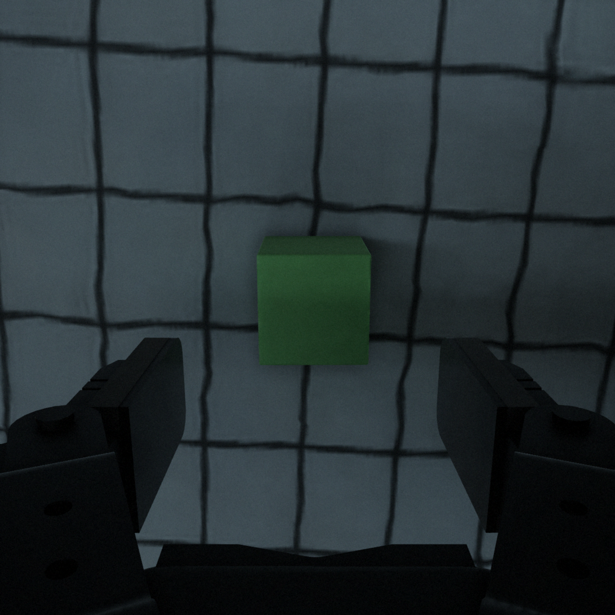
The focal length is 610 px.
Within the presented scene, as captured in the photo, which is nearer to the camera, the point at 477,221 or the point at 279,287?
the point at 279,287

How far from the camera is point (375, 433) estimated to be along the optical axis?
237mm

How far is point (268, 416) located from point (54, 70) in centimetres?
14.4

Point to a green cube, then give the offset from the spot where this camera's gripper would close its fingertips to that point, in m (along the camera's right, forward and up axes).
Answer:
(314, 299), offset (0.001, 0.058, 0.019)

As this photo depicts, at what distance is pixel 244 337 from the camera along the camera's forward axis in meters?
0.23

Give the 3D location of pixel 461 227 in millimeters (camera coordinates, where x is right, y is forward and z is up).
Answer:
(55, 217, 29)

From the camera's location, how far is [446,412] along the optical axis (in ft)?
0.41

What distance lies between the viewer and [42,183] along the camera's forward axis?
0.21 meters

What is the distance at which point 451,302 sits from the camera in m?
0.22

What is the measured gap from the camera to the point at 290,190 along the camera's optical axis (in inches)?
8.41

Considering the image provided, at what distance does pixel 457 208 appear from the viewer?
215 mm

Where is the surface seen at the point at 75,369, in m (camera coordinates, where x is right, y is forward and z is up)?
(-0.088, 0.230, -0.023)

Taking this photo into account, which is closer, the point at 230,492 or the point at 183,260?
the point at 183,260

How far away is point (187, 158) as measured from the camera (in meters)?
0.21

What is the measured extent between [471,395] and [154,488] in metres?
0.06

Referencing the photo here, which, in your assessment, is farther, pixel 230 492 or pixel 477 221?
pixel 230 492

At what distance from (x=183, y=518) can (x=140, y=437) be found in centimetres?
16.6

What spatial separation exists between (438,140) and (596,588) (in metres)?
0.18
